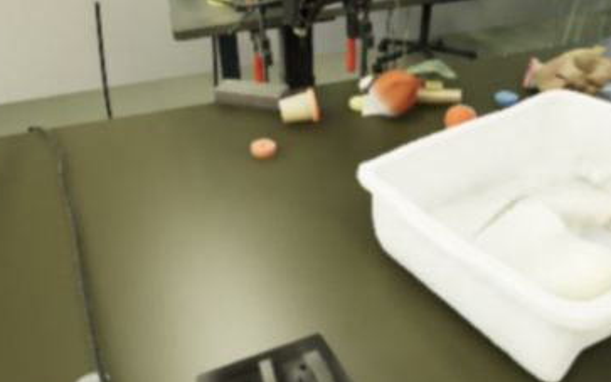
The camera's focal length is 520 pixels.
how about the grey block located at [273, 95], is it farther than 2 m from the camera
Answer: No.
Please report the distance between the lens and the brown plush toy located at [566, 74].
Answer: Maybe 0.813 m.
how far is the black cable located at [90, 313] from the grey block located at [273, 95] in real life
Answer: I get 0.490 m.
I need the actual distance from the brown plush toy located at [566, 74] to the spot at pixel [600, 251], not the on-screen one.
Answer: approx 0.488 m
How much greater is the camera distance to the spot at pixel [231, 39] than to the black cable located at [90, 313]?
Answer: Estimated 1.421 m.
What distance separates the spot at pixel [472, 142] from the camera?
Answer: The depth is 0.624 m.
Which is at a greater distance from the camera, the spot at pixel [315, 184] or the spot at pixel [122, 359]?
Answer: It's the spot at pixel [315, 184].
